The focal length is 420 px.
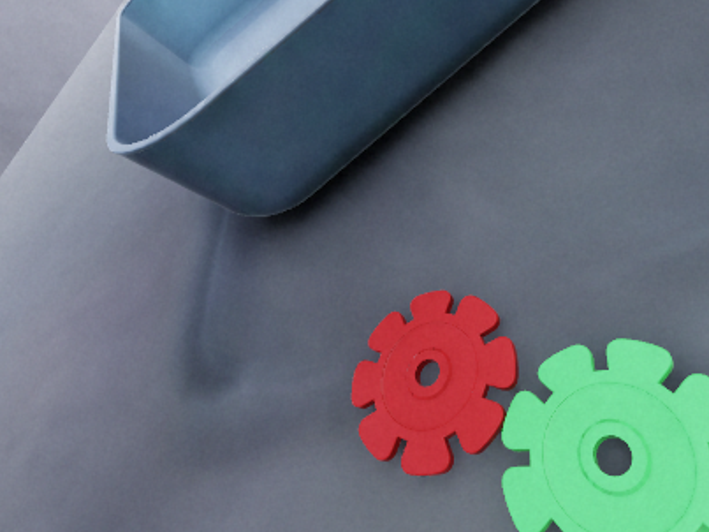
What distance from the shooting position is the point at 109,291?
172 millimetres

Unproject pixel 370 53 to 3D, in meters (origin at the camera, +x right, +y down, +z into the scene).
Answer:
(0.006, -0.048, 0.097)

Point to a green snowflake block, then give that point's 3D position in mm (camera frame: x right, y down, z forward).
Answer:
[679, 488], at (39, 27, 43)

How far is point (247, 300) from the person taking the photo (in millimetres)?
122

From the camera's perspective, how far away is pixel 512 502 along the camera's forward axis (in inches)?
2.18

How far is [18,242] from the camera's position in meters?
0.263

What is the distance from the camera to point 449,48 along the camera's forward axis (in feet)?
0.338

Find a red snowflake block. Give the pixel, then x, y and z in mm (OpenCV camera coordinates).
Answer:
(396,395), at (9, 23, 76)

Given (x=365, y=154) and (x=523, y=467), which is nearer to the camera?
(x=523, y=467)

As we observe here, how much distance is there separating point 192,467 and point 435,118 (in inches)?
3.95

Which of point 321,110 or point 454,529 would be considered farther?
point 321,110

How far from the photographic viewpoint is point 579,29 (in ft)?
0.314

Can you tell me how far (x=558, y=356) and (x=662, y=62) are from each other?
69 mm

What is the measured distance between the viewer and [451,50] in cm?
10.3

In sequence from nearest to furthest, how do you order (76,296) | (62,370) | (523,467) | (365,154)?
(523,467), (365,154), (62,370), (76,296)

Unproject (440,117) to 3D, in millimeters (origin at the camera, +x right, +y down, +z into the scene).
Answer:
(25, -41, 112)

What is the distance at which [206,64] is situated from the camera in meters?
0.239

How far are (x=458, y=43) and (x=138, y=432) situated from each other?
125mm

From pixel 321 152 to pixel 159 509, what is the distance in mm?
86
